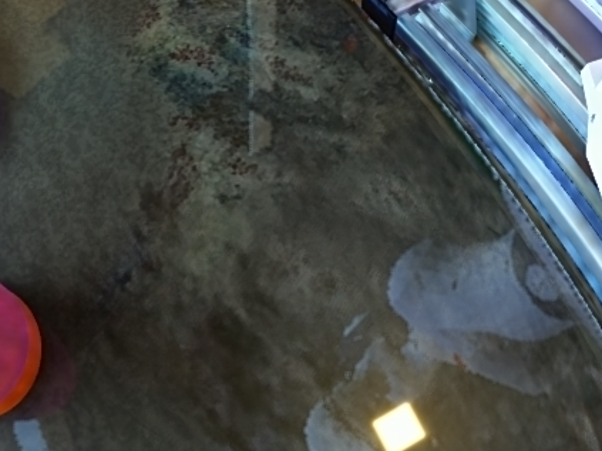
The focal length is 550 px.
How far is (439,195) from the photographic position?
306mm

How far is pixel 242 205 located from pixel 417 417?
5.68 inches

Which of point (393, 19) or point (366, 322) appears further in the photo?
point (393, 19)

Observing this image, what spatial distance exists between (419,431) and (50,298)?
7.79 inches

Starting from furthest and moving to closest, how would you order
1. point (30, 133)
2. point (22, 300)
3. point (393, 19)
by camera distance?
1. point (393, 19)
2. point (30, 133)
3. point (22, 300)

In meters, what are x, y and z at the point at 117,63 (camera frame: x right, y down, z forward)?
(-0.117, -0.104, 0.326)

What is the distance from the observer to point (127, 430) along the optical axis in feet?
0.794

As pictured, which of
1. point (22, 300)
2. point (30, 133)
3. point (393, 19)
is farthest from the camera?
point (393, 19)

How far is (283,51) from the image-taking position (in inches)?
13.33

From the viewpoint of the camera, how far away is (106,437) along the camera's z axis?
23.9cm

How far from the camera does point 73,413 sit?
242 millimetres

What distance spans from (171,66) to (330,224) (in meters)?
0.143

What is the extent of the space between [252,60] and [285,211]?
10.6 centimetres

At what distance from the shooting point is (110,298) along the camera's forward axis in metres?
0.267

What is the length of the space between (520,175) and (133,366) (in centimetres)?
27.4

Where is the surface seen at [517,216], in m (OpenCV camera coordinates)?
(0.126, -0.001, 0.304)

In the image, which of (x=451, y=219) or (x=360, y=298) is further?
(x=451, y=219)

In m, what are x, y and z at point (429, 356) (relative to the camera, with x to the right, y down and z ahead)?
(0.066, 0.067, 0.270)

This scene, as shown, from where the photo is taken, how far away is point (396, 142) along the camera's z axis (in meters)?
0.317

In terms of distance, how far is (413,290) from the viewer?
11.13 inches

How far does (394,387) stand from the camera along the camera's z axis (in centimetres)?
26.2

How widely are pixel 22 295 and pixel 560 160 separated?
0.337 metres
